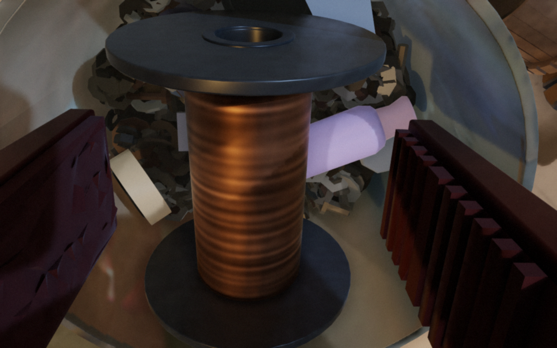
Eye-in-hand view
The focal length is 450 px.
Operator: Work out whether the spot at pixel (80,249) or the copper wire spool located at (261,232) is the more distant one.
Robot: The copper wire spool located at (261,232)
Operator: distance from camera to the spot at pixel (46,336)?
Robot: 0.054m
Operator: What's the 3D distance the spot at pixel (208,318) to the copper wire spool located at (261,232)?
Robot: 0.025m
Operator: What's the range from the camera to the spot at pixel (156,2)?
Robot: 0.113m
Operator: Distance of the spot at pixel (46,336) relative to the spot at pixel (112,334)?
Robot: 0.063m
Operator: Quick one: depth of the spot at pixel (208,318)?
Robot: 0.105m
